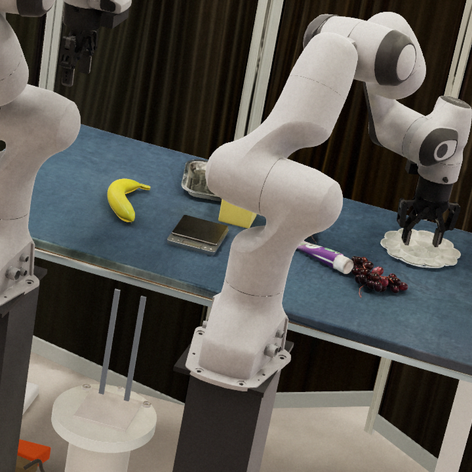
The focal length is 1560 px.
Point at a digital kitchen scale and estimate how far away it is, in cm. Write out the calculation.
Location: (206, 236)
Edges: (174, 228), (222, 241)
Apparent span = √((222 - 174)² + (241 - 228)²) = 50 px
Real span ≈ 10.2 cm
Distance from the camera = focal length · real span / apparent span = 1560 · 10.2 / 50 = 318.2 cm
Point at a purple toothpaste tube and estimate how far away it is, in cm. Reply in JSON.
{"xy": [326, 259], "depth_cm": 326.9}
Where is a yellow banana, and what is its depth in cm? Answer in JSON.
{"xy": [126, 186], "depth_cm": 336.5}
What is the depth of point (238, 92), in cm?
366.9
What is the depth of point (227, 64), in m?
3.65
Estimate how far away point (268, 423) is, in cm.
302.6
